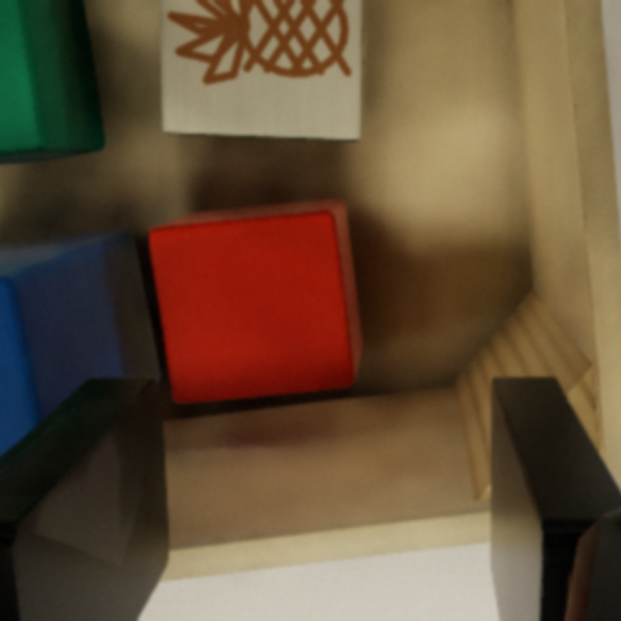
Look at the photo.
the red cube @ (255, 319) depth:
150mm.
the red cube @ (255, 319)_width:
33mm.
